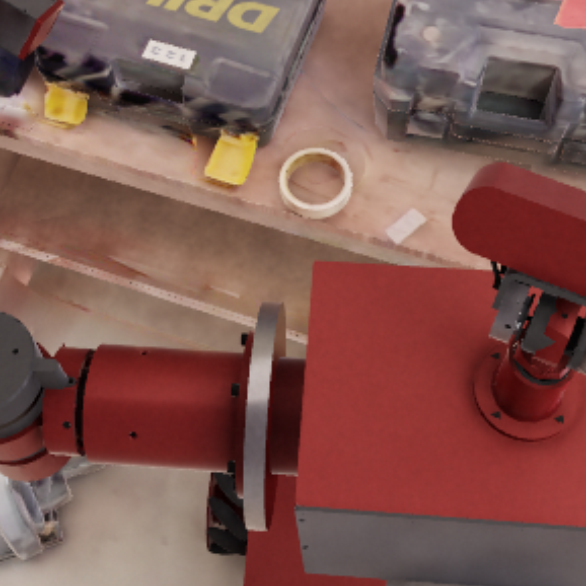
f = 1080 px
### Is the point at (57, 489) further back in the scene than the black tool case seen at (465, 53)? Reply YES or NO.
YES

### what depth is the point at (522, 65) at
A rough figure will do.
126 cm

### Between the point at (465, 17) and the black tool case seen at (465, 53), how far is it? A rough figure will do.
5 cm

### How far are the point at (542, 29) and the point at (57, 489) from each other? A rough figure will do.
123 cm

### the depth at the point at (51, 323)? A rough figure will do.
221 cm

